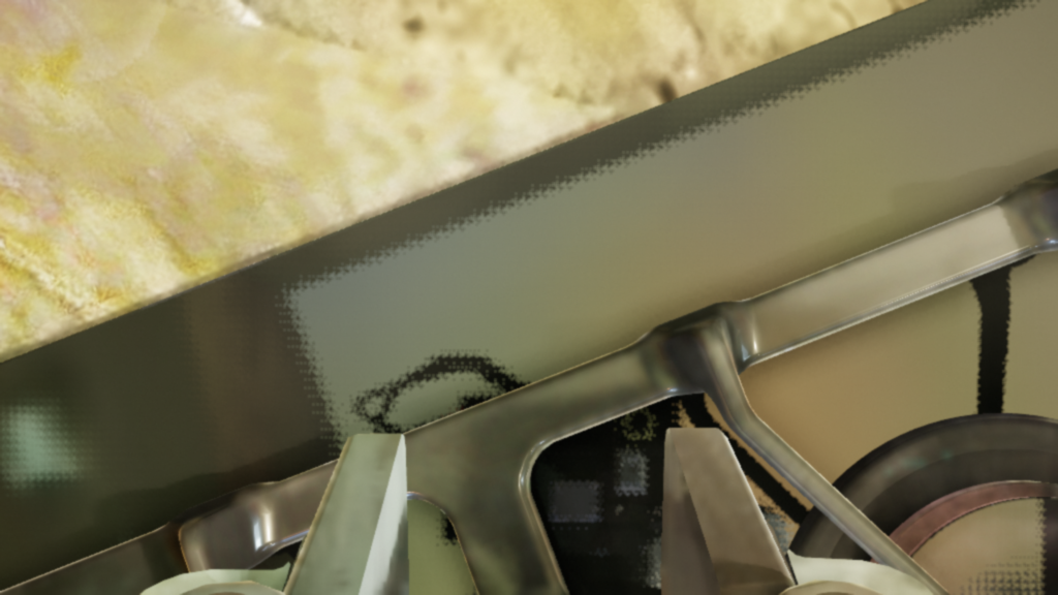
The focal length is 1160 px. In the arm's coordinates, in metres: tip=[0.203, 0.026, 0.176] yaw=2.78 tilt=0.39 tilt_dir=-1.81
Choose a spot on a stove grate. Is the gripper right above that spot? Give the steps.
Stove grate: at (499, 448)
Where the gripper would land: (566, 455)
Gap right in the image: about -0.016 m
Gap up in the image: about 0.003 m
Image right, in the arm's axes = (cos(yaw), sin(yaw)) = (cos(2.78), sin(2.78)) = (-0.935, 0.354)
Image up, in the arm's axes = (-sin(yaw), cos(yaw)) = (-0.354, -0.935)
Move = gap right * image right + gap up * image up = -0.016 * (-0.935, 0.354) + 0.003 * (-0.354, -0.935) = (0.014, -0.008) m
Target = tip + move = (0.203, 0.026) + (0.014, -0.008) = (0.217, 0.018) m
Length of the move = sqrt(0.014^2 + (-0.008)^2) = 0.016 m
Lined up (within 0.02 m)? 0.016 < 0.02, so yes
